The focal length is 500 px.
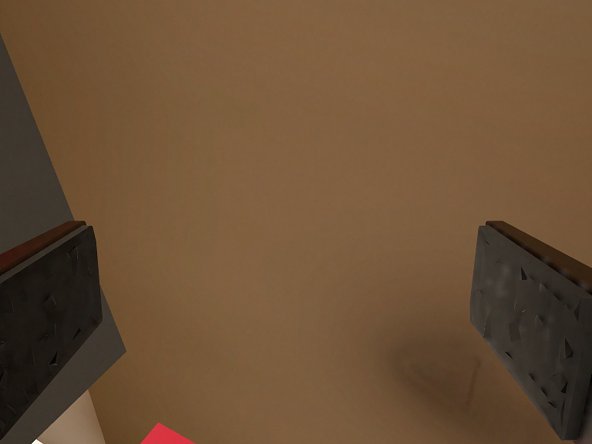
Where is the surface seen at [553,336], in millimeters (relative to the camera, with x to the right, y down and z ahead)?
(41, 18, 80)

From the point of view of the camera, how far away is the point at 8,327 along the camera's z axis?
80mm

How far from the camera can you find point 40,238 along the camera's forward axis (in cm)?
10.0

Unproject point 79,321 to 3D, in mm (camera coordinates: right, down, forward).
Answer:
(-46, 21, 106)

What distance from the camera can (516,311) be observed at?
9.3cm

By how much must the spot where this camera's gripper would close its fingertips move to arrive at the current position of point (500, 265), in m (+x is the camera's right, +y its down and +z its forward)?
(0.044, -0.003, -0.016)

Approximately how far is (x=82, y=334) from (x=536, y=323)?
90 millimetres

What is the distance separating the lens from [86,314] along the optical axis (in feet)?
0.358

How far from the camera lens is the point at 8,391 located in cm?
8.0

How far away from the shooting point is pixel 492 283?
105mm

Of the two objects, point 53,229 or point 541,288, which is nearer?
point 541,288

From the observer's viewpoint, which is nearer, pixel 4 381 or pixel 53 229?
pixel 4 381

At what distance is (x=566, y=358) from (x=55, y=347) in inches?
3.52

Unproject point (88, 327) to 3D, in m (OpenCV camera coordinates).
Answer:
(-0.046, 0.023, 0.110)

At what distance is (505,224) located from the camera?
11.0 centimetres

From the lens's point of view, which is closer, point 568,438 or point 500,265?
point 568,438

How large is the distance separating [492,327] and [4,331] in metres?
0.091

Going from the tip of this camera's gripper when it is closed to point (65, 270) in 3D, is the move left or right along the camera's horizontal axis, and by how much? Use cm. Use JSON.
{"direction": "left", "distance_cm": 4.4}

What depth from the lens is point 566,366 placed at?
7.6cm

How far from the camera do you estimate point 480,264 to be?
11.2 centimetres

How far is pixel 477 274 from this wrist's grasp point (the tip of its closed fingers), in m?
0.044

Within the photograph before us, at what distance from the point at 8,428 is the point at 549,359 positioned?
88 millimetres

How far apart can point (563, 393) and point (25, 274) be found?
0.295ft
